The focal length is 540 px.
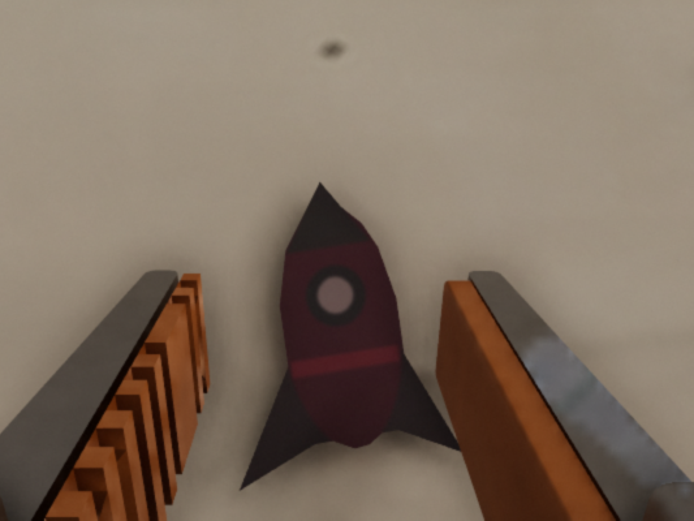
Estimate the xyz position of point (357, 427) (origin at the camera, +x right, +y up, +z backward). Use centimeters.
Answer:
(0.2, -2.5, -8.2)

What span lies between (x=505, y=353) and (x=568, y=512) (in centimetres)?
1.9

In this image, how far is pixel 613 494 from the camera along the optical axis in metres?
0.036

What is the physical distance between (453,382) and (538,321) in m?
0.012

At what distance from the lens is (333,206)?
8.9cm

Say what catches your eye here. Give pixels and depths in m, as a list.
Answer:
- dark red cutout [340,345]: 0.084 m

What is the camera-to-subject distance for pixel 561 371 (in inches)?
1.91

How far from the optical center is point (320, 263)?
0.087 meters

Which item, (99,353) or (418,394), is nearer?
(99,353)

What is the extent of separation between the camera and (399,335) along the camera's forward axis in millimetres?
85

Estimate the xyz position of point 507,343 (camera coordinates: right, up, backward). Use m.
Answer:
(0.016, -0.008, -0.054)

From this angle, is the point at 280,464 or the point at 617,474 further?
the point at 280,464

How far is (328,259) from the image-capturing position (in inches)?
3.44

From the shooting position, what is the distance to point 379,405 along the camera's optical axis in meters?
0.083

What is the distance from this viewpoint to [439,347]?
0.070 meters
